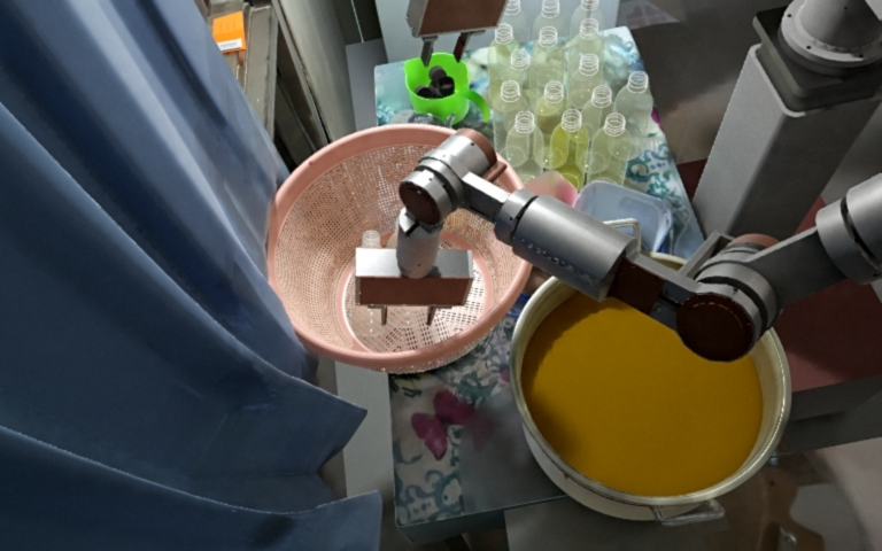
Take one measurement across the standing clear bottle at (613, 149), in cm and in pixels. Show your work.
Actual size ~ 6.0 cm
Opposite edges: (591, 147), (629, 152)
Size in pixels = sqrt((629 - 591)**2 + (152 - 147)**2) = 38 px
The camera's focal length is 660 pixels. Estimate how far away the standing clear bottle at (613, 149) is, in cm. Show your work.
Distance from the camera = focal length * actual size / size in pixels = 660 * 6.0 / 38 = 104.2 cm
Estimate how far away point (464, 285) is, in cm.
86.6
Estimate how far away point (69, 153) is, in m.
0.456
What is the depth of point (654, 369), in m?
0.882
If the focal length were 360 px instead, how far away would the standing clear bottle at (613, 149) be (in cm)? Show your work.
Distance from the camera = focal length * actual size / size in pixels = 360 * 6.0 / 38 = 56.8 cm
